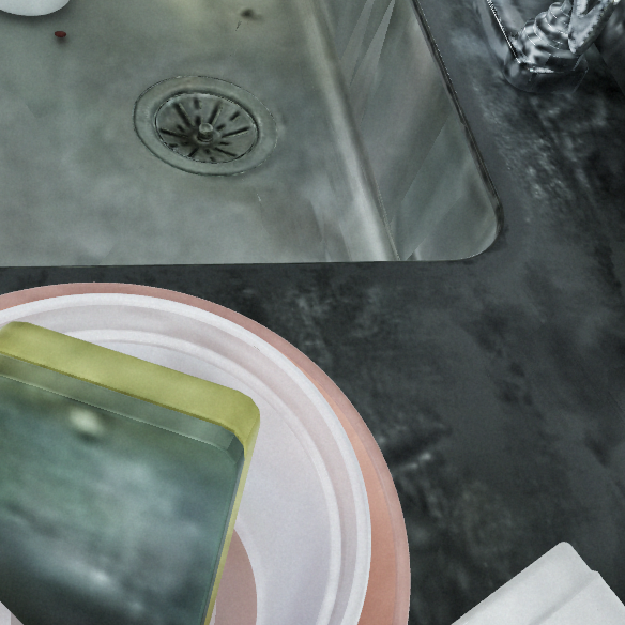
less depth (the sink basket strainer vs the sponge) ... sponge
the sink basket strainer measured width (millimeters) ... 80
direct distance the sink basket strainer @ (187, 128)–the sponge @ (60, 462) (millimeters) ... 499
